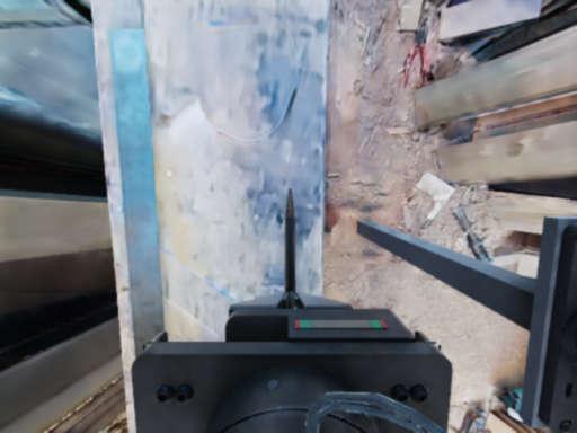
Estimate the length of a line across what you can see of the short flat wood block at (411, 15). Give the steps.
Real size ≈ 7.2 cm
Edges: (397, 13), (420, 17)
Size in the image = sqrt((420 - 397)^2 + (17 - 13)^2) = 23 px
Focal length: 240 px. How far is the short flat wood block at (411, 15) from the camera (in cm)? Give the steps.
Depth = focal length * real size / size in the image = 240 * 7.2 / 23 = 75.1 cm
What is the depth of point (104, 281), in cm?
54.8
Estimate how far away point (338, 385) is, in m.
0.074
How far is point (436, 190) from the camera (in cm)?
84.6
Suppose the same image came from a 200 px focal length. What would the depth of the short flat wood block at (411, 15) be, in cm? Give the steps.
Depth = focal length * real size / size in the image = 200 * 7.2 / 23 = 62.6 cm
